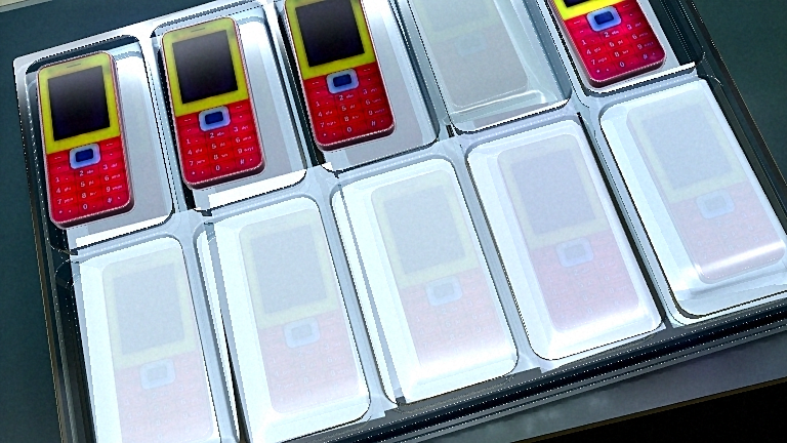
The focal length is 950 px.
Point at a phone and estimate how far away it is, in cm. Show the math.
Position in the image: (72, 119)
Edges: (42, 146), (127, 133)
Size in pixels = √((127 − 42)² + (146 − 133)²) = 86 px
Physical size ≈ 5.6 cm
Distance = focal length × physical size / size in pixels = 950 × 5.6 / 86 = 61.9 cm
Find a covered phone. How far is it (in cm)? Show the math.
Position in the image: (565, 242)
Edges: (503, 259), (618, 219)
Size in pixels = √((618 − 503)² + (259 − 219)²) = 122 px
Physical size ≈ 7.3 cm
Distance = focal length × physical size / size in pixels = 950 × 7.3 / 122 = 56.8 cm
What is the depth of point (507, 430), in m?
0.560
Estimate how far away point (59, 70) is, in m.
0.651
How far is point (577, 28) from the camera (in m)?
0.627
